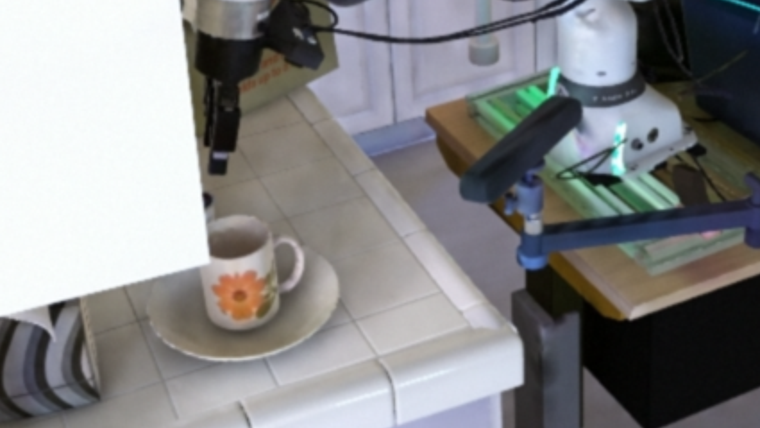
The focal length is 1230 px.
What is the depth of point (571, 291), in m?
1.905
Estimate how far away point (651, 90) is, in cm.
180.9
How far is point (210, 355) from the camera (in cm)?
130.5
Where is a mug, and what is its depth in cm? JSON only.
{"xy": [231, 242], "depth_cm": 139.7}
